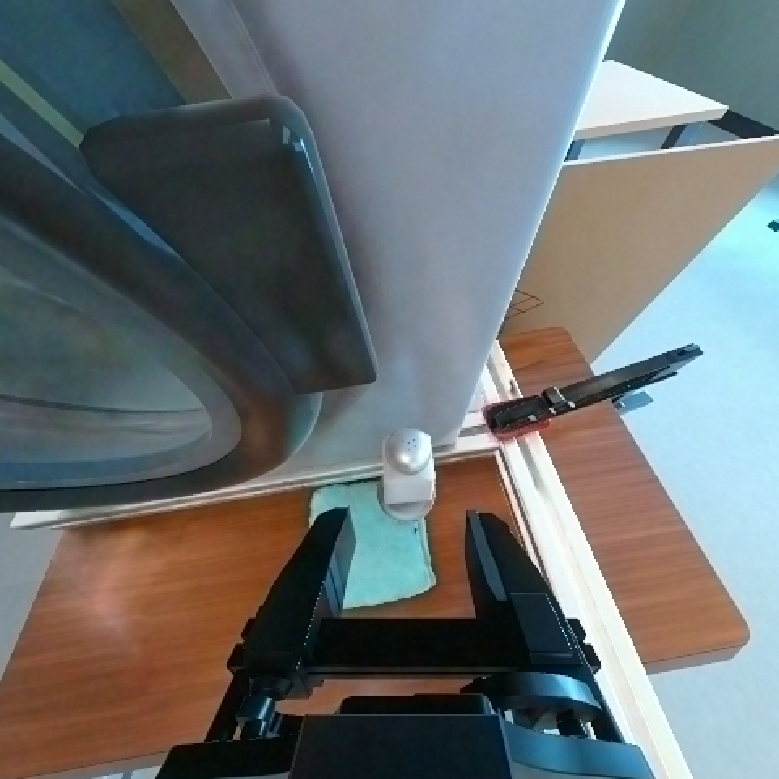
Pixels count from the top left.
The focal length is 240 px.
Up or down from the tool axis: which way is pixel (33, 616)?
It's down in the gripper's frame.

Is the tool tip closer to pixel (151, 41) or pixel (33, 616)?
Pretty sure it's pixel (151, 41).

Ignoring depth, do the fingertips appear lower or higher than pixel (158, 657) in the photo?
In the photo, the fingertips appear higher than pixel (158, 657).

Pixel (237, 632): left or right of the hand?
Left!

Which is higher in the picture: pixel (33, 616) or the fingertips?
The fingertips are higher in the picture.

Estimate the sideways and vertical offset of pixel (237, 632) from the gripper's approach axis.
It's 14.7 centimetres to the left and 16.6 centimetres down.

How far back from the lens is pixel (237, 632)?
I'd estimate 20.6 centimetres.

